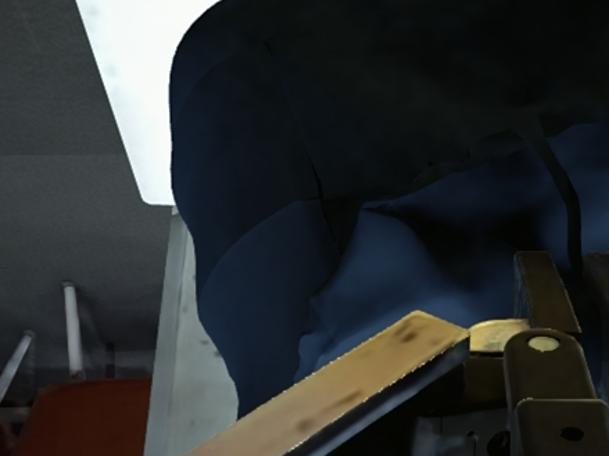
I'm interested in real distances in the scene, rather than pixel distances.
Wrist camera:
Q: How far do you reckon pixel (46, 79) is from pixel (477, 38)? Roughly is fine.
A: ~157 cm
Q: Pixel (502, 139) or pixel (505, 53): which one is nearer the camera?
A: pixel (502, 139)
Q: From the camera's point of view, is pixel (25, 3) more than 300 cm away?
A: no
